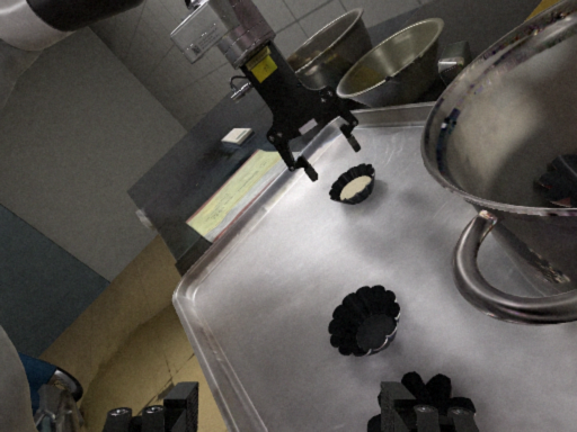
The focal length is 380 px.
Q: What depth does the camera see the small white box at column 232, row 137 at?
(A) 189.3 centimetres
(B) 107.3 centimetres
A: (B)
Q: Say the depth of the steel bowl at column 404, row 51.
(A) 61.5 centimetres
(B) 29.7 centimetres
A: (A)
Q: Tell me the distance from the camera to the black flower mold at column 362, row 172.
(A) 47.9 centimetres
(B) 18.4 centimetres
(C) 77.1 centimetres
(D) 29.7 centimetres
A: (A)
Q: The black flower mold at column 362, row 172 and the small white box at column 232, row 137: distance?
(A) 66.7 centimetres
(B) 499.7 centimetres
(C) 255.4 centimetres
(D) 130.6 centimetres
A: (A)
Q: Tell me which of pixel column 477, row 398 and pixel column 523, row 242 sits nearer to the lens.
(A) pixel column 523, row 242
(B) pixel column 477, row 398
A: (A)
